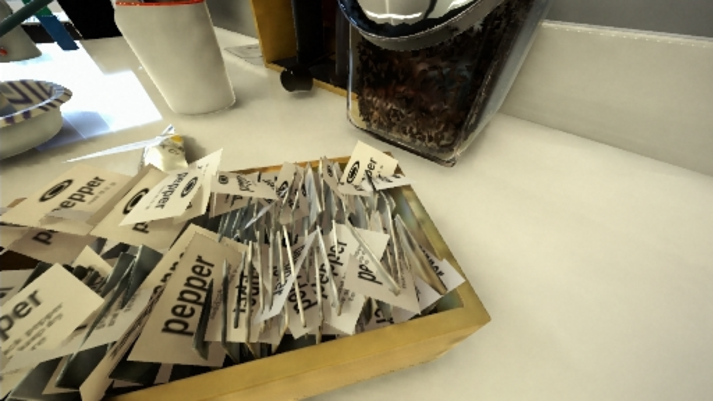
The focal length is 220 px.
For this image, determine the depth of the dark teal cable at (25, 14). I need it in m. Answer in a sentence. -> The dark teal cable at (25, 14) sits 0.260 meters from the camera.
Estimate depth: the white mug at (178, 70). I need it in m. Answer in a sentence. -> Seen from the camera, the white mug at (178, 70) lies at a depth of 0.240 meters.
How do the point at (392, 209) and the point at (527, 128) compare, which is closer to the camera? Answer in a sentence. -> In the comparison between the point at (392, 209) and the point at (527, 128), the closer to the camera is the point at (392, 209).
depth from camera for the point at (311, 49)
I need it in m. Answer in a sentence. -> The estimated depth of the point at (311, 49) from the camera is 0.391 meters.
